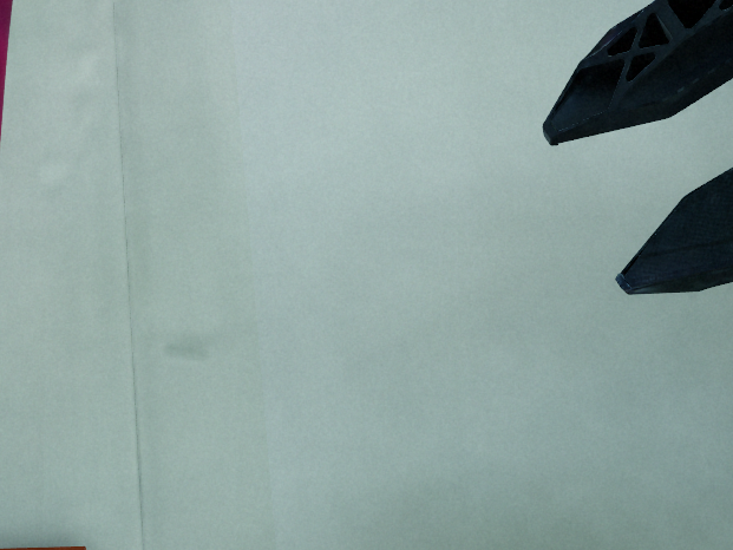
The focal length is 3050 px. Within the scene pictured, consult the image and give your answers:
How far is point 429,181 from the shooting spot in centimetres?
100.0

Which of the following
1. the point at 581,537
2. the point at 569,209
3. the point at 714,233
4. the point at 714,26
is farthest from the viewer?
the point at 569,209

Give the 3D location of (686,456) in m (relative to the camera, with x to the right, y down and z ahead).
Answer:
(0.098, 0.056, 0.936)

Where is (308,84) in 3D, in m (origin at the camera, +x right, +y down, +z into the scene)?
(-0.019, -0.064, 1.025)

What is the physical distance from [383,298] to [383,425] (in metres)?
0.05

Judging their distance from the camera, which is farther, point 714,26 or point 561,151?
point 561,151

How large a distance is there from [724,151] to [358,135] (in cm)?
12.1

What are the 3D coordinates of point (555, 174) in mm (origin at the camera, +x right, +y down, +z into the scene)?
(62, -33, 1000)

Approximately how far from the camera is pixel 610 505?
92.7cm

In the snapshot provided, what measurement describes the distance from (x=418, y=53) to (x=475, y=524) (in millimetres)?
185

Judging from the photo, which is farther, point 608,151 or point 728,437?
point 608,151

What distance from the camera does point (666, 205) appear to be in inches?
39.02

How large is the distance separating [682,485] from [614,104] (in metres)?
0.23

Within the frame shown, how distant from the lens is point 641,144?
3.301 ft

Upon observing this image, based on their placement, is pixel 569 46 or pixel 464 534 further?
pixel 569 46

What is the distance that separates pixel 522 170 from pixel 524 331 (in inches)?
2.51

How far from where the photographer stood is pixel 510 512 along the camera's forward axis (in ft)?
3.04

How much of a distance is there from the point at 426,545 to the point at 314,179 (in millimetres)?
144

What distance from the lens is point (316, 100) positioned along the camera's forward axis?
1.02 m

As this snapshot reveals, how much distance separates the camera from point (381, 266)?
3.219 ft

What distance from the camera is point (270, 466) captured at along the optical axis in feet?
3.08

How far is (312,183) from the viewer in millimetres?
1001

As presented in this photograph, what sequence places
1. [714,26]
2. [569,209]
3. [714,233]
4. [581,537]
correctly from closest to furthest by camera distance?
[714,26] → [714,233] → [581,537] → [569,209]
